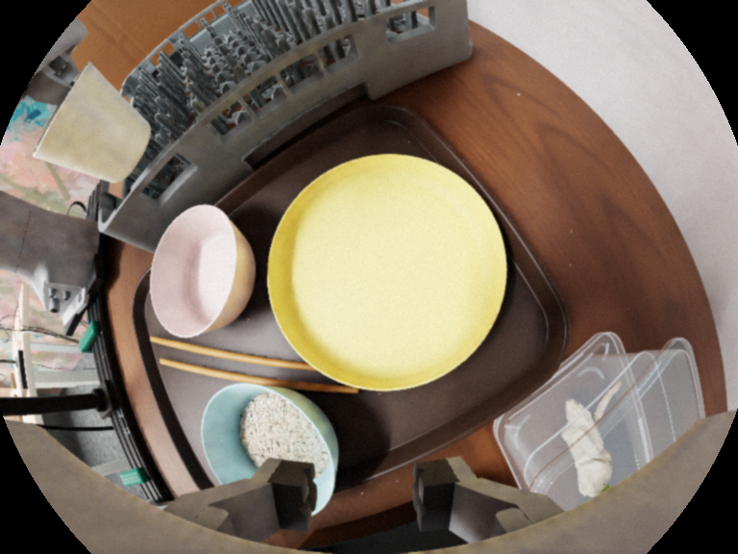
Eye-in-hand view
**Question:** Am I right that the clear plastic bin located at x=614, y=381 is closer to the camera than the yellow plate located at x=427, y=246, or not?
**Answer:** Yes

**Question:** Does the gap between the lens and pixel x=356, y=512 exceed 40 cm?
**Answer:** No

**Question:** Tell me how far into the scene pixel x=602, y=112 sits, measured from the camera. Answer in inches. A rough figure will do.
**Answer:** Roughly 8 in.

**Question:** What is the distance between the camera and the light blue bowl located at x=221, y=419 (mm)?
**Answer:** The light blue bowl located at x=221, y=419 sits about 187 mm away.

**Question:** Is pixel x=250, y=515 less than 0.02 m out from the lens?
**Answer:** No

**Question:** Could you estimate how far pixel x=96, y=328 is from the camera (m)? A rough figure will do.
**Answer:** I'd estimate 0.26 m.

